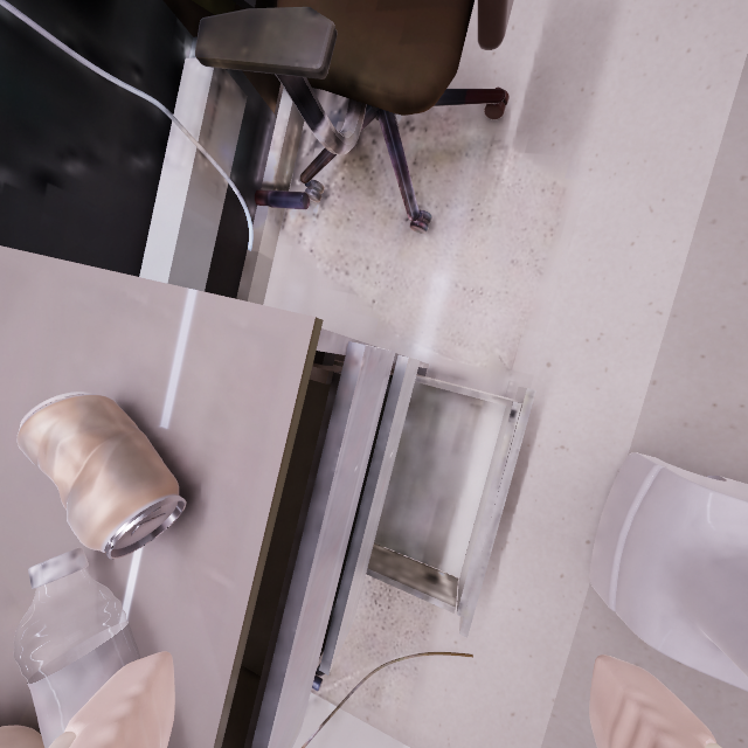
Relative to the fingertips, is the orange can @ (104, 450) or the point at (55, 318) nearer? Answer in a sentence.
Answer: Out of the orange can @ (104, 450) and the point at (55, 318), the TCP is closer to the orange can @ (104, 450).
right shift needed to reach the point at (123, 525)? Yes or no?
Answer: no
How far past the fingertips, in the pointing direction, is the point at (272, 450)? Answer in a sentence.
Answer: Projected onto the approach axis, the distance from the fingertips to the point at (272, 450) comes to 15.9 centimeters.
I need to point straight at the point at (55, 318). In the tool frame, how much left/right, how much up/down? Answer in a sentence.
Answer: The in-plane displacement from the gripper axis to the point at (55, 318) amounts to 30.6 centimeters to the left and 11.2 centimeters up.
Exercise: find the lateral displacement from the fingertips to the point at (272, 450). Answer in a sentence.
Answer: The arm's lateral step to align the jaws with the point at (272, 450) is 7.9 centimeters to the left.
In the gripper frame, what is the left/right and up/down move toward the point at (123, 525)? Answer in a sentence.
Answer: Aligning the claw with the point at (123, 525) in the gripper's own frame takes 16.6 centimeters to the left and 2.9 centimeters down.
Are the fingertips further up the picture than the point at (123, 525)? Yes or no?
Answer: No.
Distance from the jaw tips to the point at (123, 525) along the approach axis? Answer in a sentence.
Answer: Along where the gripper points, the separation between its tips and the point at (123, 525) is 12.1 centimeters.
